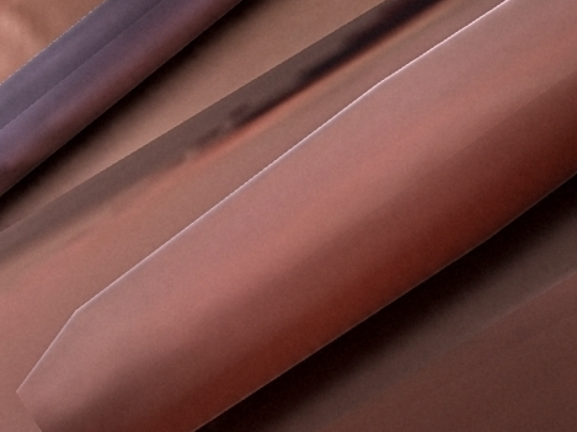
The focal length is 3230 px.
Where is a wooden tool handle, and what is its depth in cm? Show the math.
Position in the image: (276, 264)
Opposite edges: (283, 153), (383, 307)
Span in the image = √((383 − 283)² + (307 − 153)²) = 184 px
Physical span ≈ 2.9 cm
Distance from the camera = focal length × physical span / span in the image = 3230 × 2.9 / 184 = 50.9 cm
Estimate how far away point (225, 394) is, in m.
0.499
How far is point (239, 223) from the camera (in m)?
0.499
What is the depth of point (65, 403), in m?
0.498
